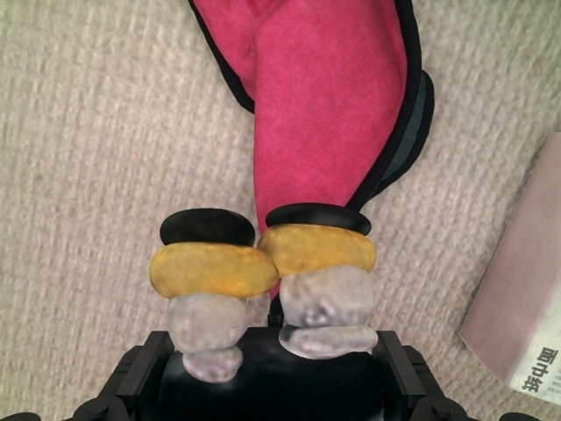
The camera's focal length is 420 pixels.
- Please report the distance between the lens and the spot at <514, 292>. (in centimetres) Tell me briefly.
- Its depth is about 23.1 centimetres.
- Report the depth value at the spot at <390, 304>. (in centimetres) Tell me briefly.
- 27.0 centimetres or so.
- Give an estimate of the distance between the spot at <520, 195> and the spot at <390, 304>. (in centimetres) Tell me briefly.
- Roughly 10.2 centimetres.
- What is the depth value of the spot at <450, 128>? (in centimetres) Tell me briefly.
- Roughly 24.4 centimetres.
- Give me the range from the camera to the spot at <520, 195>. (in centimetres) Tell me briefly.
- 25.2 centimetres or so.
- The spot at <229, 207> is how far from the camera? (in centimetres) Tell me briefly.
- That's 25.4 centimetres.
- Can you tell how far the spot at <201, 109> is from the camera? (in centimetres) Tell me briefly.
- Looks like 24.1 centimetres.
